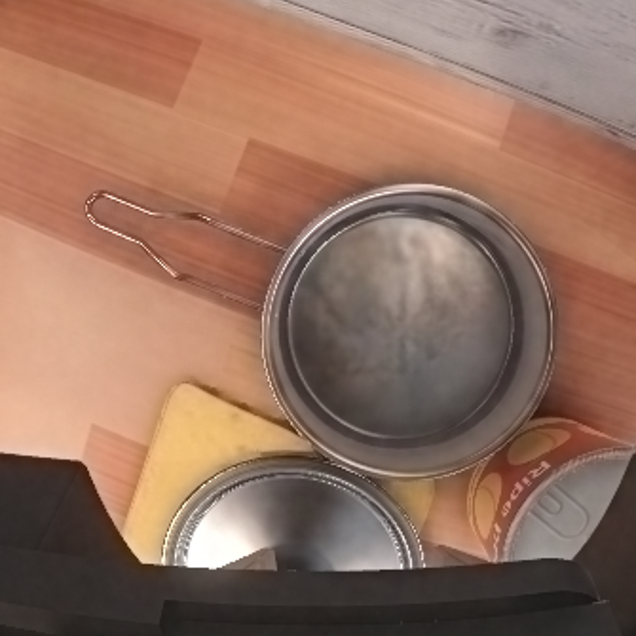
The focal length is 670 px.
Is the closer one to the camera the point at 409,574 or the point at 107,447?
the point at 409,574

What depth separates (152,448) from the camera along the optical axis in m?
0.233

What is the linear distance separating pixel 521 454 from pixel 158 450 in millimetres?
125

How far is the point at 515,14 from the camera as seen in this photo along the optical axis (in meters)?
0.162

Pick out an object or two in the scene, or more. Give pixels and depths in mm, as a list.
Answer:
- yellow cloth (226, 430): 233 mm
- silver container (448, 354): 235 mm

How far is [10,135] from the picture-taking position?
22.9 centimetres

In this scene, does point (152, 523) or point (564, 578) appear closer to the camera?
point (564, 578)

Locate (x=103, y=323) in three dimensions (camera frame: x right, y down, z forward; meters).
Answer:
(-0.078, 0.003, 0.234)

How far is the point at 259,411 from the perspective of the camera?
236mm

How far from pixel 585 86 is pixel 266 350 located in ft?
0.433

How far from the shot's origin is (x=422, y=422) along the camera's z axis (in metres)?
0.236

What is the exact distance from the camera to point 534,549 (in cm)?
19.2

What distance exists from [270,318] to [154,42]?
0.369ft

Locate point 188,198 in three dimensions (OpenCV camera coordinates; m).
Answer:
(-0.046, -0.042, 0.231)

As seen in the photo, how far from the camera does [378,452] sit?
227mm

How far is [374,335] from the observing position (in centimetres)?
23.4

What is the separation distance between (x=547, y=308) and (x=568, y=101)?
0.073 m
